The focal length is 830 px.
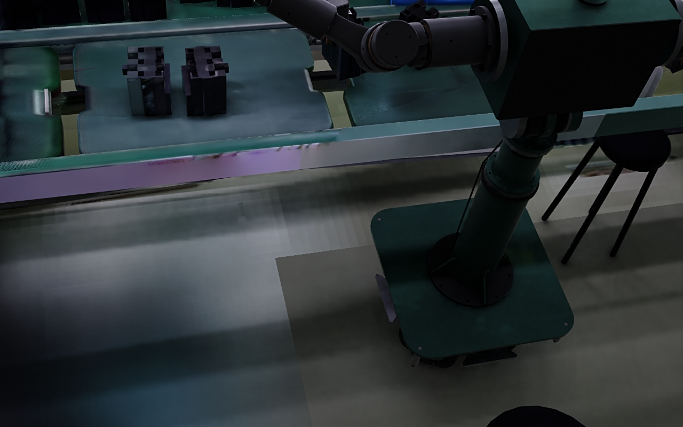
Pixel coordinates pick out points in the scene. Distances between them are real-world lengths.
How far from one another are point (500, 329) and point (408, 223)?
0.417 metres

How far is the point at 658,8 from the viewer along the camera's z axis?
1.594m

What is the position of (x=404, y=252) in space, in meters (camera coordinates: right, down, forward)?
(0.182, 0.112, 2.393)

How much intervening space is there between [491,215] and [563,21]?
0.651m

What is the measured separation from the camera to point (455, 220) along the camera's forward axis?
2484 millimetres

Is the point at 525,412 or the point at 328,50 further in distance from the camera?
the point at 328,50

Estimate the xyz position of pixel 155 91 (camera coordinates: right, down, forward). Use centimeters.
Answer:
(-43.4, -28.5, 192.1)

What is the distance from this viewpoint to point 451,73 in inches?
86.16

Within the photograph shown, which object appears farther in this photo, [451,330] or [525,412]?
[451,330]

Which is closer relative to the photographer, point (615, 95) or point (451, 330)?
point (615, 95)

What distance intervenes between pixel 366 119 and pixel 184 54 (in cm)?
50.2

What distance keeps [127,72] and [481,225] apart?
0.949 meters

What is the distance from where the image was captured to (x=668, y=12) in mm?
1590

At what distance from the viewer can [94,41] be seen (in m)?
2.113

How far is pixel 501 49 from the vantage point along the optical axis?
1553 millimetres

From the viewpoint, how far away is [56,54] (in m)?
2.064

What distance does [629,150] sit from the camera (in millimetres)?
2369
